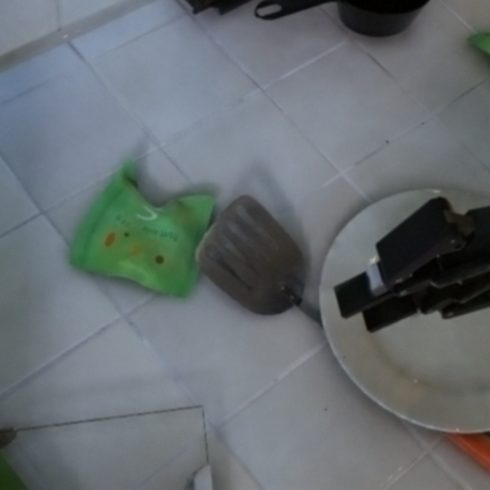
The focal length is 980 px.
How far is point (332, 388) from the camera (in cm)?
73.7
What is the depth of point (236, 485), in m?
0.683
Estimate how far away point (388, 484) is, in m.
0.704
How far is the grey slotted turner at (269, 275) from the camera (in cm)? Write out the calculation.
True size ≈ 11.5 cm
Edges: (215, 221), (319, 325)
Size in the image = √((319 − 215)² + (325 − 221)²) = 147 px
Distance = focal length × true size ÷ size in the image = 980 × 11.5 ÷ 147 = 76.7 cm
